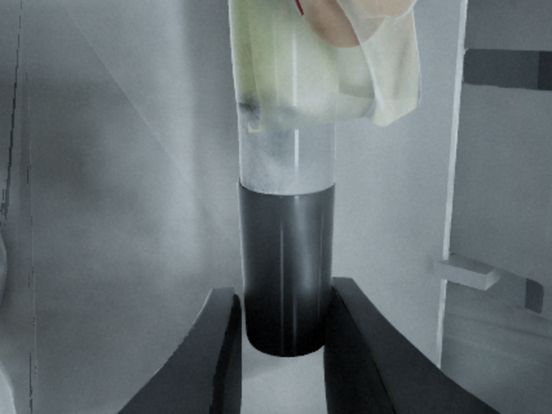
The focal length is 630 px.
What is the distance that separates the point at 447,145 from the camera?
121 mm

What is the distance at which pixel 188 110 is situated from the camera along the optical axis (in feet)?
0.423

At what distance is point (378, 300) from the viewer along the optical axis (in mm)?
144

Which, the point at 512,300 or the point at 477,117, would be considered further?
the point at 512,300

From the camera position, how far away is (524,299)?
4.273ft

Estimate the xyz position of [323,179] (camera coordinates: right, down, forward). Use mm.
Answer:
(7, -4, 98)

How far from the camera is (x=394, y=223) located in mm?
135

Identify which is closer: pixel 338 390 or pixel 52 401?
pixel 338 390

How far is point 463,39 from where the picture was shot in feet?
0.376

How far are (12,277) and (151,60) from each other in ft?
0.161

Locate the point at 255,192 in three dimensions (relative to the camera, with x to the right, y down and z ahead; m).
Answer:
(-0.003, -0.002, 0.098)

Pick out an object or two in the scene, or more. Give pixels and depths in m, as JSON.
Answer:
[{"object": "black cylinder", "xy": [278, 224], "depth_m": 0.098}]

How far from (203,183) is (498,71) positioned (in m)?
1.064

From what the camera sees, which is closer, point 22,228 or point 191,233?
point 22,228

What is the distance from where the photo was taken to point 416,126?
12.6 cm

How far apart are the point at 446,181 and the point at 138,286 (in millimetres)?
66

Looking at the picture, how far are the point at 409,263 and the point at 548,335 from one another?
0.104 feet

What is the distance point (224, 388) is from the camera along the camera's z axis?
0.087 meters
